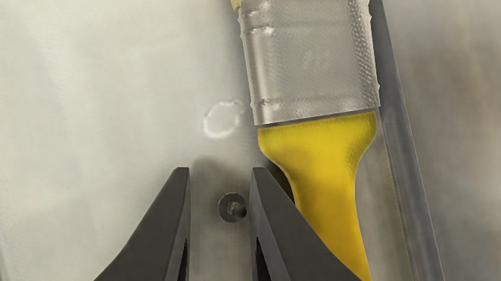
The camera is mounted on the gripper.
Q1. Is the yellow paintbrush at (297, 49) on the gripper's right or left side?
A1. Right, I think.

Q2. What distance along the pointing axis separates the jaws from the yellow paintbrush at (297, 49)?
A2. About 2.0 centimetres, forward only.

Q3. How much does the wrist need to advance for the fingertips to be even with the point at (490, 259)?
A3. Roughly 0.8 centimetres.

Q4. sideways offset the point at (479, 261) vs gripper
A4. Looks like 8.4 centimetres right.

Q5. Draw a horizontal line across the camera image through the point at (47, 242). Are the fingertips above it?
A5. Yes.

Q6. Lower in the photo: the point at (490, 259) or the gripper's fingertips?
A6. The point at (490, 259) is lower in the photo.

